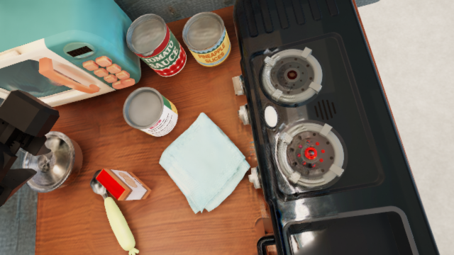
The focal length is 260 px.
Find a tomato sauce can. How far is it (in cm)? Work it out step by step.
Location: (164, 57)
Edges: (143, 60), (171, 31)
Apparent size = √((171 − 143)² + (60 − 31)²) = 40 px
True size ≈ 6.1 cm
Distance = focal length × true size / apparent size = 260 × 6.1 / 40 = 39.6 cm
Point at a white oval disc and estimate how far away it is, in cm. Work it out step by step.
Location: (271, 112)
Edges: (270, 106), (270, 126)
Apparent size = 126 − 106 = 20 px
True size ≈ 2.9 cm
Distance = focal length × true size / apparent size = 260 × 2.9 / 20 = 37.7 cm
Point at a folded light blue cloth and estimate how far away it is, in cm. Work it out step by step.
Location: (216, 172)
Edges: (175, 139), (230, 194)
Apparent size = √((230 − 175)² + (194 − 139)²) = 78 px
True size ≈ 12.2 cm
Distance = focal length × true size / apparent size = 260 × 12.2 / 78 = 40.7 cm
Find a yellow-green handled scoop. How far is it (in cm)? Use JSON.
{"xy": [125, 234], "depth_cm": 38.4}
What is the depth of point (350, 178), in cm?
31.9
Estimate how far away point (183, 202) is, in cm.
39.5
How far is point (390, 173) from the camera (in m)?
0.309
